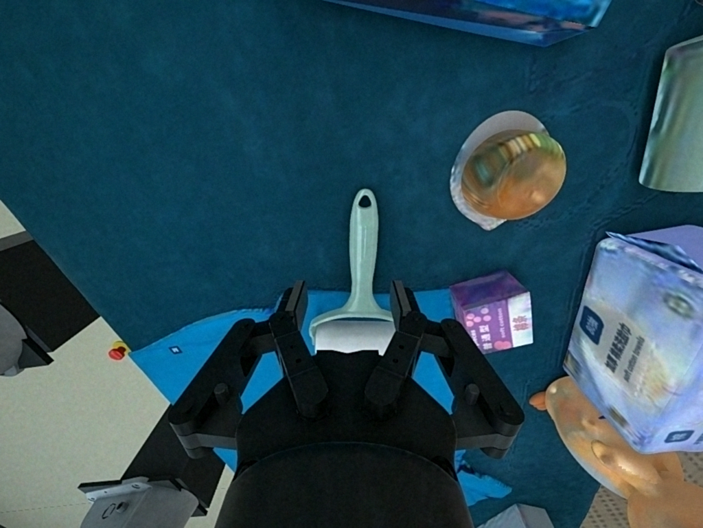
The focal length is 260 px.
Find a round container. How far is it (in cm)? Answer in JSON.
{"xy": [490, 172], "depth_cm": 19.9}
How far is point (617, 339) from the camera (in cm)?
25.8
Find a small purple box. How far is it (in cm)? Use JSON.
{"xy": [498, 328], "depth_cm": 26.4}
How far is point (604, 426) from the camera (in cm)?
29.4
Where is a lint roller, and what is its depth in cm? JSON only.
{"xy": [337, 339], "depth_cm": 28.1}
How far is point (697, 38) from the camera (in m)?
0.188
